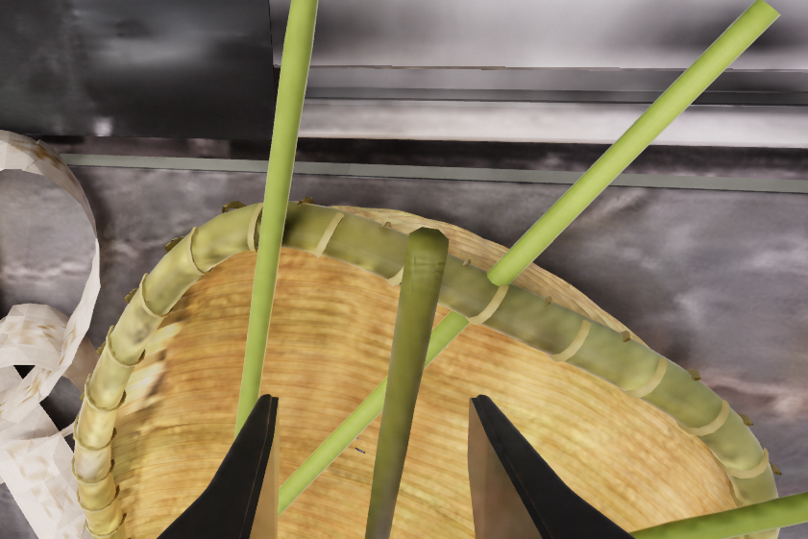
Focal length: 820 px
gripper-frame offset to the surface at (x=712, y=134), in inches? Format: JSON Count right and down and forward as positive.
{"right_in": 3.4, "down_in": -1.5, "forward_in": 3.0}
Need the left-right offset of the surface at (x=343, y=0) wrt the fingertips. (Unit: inches) Format: JSON Count right as positive.
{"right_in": -0.1}
I need to know whether the surface at (x=577, y=249) is less than 9.8in from the hand's fingertips. Format: JSON
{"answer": true}
how far till the fingertips are even with the surface at (x=343, y=0)
(Unit: inches) Format: JSON
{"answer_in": 3.1}
Gripper vs the surface at (x=343, y=0) in the camera picture: move up or move down to point straight at it? Format: JSON
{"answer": "up"}
